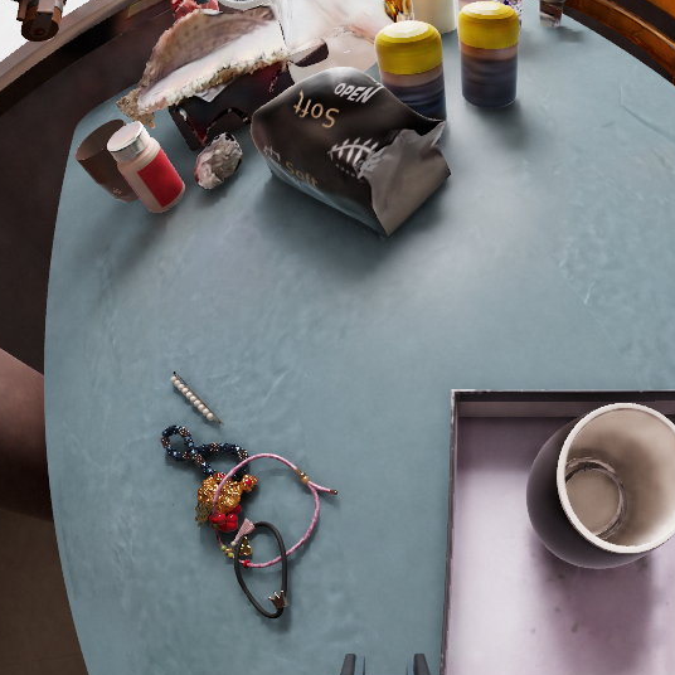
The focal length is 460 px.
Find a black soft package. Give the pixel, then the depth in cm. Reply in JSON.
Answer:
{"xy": [364, 150], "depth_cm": 32.1}

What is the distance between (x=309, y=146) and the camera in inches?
13.07

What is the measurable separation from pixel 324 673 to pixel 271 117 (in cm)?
40.9

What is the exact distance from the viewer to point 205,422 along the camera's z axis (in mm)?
325

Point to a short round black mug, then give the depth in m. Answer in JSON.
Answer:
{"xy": [652, 491], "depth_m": 0.207}

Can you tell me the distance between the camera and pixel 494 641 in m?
0.209

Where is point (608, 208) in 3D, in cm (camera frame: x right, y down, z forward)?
(22.8, -11.3, 32.9)

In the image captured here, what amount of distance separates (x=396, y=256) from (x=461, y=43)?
0.778ft

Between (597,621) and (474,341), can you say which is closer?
(597,621)

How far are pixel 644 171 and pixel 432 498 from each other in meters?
0.352

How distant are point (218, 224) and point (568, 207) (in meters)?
0.318

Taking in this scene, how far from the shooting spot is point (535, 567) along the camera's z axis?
0.734 feet

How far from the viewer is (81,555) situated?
297 mm

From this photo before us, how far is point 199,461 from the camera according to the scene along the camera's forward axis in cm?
30.1

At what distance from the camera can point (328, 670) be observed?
0.738 feet

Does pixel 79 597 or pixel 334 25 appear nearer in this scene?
pixel 79 597

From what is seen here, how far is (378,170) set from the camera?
32.9 cm

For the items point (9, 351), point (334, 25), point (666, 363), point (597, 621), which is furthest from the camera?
point (9, 351)

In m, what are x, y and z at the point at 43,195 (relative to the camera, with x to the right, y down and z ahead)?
(-0.657, -0.316, 0.839)
